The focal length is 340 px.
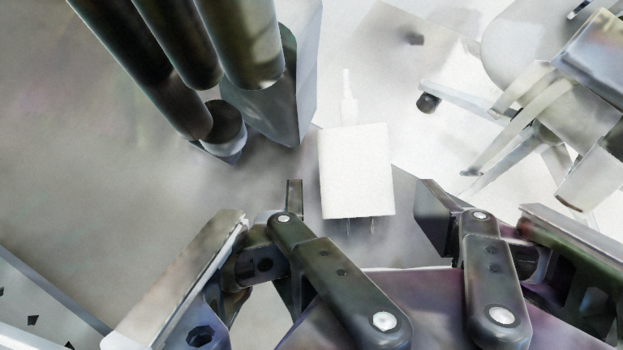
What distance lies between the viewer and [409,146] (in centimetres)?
106.5

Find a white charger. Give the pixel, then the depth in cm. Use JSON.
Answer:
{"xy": [353, 173], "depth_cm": 17.4}

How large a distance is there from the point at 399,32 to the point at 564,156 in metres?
0.680

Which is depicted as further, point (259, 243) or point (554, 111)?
point (554, 111)

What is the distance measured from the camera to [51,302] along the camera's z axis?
17.1 cm

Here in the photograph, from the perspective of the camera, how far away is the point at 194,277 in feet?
0.275

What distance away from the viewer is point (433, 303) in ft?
0.277

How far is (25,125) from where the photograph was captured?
222 millimetres

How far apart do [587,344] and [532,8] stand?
0.733 meters

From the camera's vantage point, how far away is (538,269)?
4.65 inches

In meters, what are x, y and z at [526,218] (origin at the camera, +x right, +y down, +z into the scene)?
(0.076, 0.015, 0.119)

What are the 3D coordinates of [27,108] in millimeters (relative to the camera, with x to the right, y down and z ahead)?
(-191, -45, 226)

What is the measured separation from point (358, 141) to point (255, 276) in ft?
0.296

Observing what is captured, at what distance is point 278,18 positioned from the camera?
0.334 feet

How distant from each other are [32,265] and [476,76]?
1260 mm

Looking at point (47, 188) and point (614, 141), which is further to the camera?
point (614, 141)

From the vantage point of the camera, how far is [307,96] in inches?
6.14

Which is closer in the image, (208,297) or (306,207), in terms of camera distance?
(208,297)
